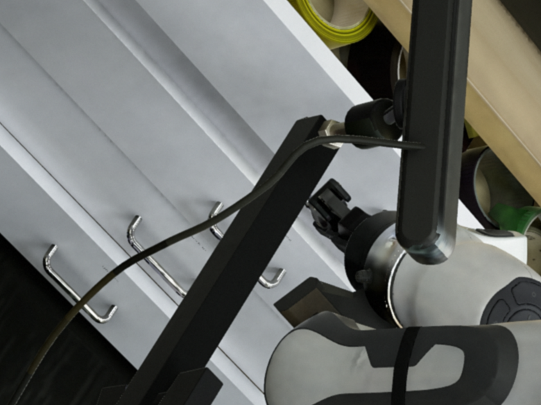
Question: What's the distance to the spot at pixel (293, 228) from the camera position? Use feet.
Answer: 7.1 feet

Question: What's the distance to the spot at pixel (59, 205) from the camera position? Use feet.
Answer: 7.7 feet

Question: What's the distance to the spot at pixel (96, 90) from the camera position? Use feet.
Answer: 7.1 feet

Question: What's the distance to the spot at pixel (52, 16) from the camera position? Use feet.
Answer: 6.9 feet

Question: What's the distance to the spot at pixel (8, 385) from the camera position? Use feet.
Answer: 8.5 feet

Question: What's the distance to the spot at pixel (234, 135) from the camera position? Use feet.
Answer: 7.0 feet

